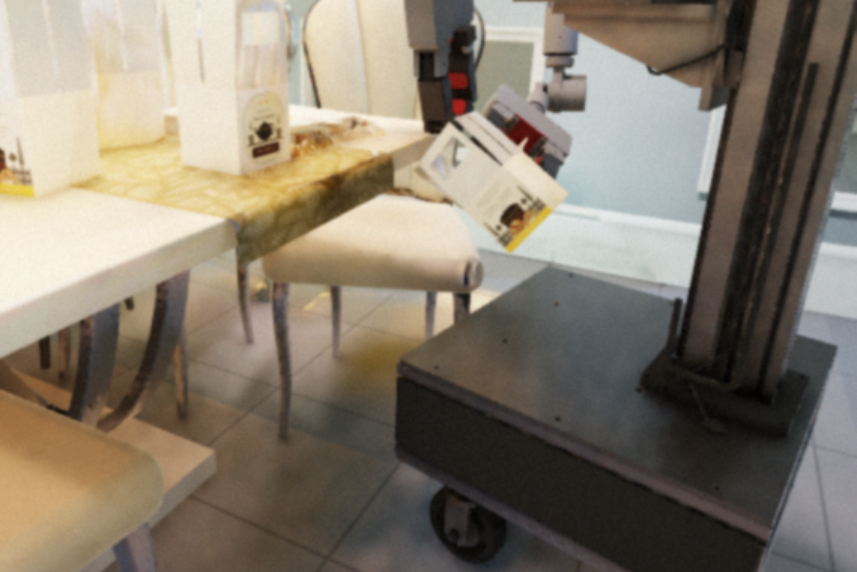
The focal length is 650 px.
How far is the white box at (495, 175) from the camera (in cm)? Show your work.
Physical size: about 20.6 cm
Edge pixels: (442, 130), (545, 219)
Size in pixels = sqrt((545 - 442)^2 + (219 - 130)^2) = 136 px
Depth = focal length * physical size / size in pixels = 650 * 20.6 / 136 = 98.5 cm
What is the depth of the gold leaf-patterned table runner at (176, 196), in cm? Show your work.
Physical size: about 32.3 cm
Edge pixels: (72, 187), (348, 212)
Size in pixels = sqrt((348 - 72)^2 + (212 - 187)^2) = 277 px
Depth = focal length * physical size / size in pixels = 650 * 32.3 / 277 = 75.8 cm
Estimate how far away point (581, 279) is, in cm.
131.1
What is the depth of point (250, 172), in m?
0.815
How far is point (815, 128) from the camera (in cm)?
76.5
